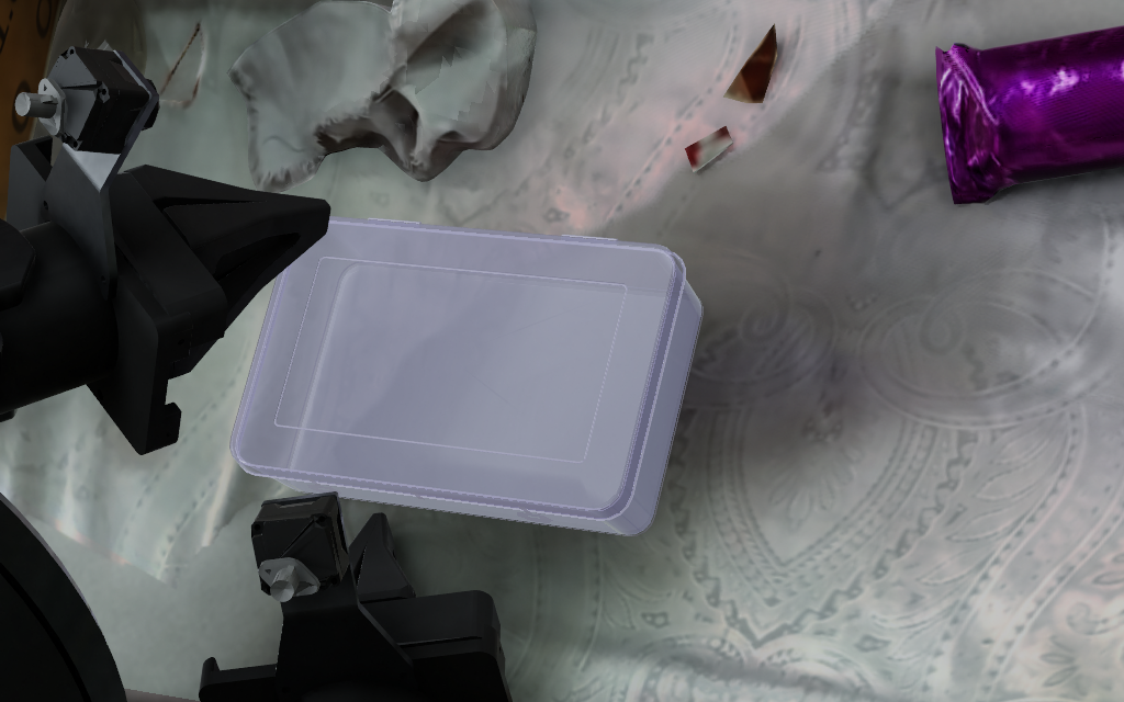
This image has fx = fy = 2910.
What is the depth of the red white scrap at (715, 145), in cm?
111.4
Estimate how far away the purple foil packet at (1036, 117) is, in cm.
103.9
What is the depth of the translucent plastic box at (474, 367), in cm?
109.2
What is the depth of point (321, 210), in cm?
104.1
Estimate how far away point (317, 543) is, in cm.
91.6
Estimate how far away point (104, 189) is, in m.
0.949
